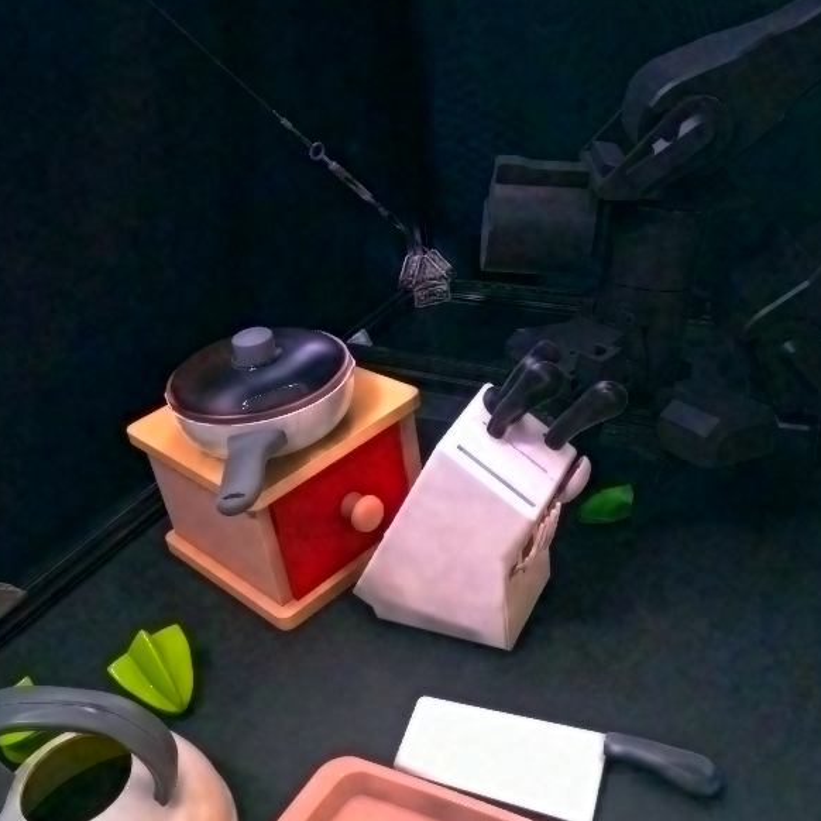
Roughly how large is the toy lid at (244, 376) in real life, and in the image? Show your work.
True size ≈ 11.9 cm
Edge pixels: (166, 396), (348, 350)
Apparent size = √((348 − 166)² + (396 − 350)²) = 188 px
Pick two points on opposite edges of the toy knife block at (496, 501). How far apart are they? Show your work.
True size ≈ 14.6 cm
Edge pixels: (426, 630), (541, 422)
Apparent size = √((541 − 426)² + (630 − 422)²) = 238 px
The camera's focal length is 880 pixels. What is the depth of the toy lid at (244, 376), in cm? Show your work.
Distance = focal length × true size / apparent size = 880 × 11.9 / 188 = 55.7 cm
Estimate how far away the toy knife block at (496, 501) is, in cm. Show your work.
Distance = focal length × true size / apparent size = 880 × 14.6 / 238 = 54.0 cm
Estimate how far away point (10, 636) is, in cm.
60.6
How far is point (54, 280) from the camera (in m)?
0.612
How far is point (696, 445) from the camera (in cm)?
49.2
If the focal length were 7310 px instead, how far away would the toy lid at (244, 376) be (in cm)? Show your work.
Distance = focal length × true size / apparent size = 7310 × 11.9 / 188 = 462.7 cm
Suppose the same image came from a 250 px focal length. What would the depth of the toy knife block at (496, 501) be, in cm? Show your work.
Distance = focal length × true size / apparent size = 250 × 14.6 / 238 = 15.3 cm
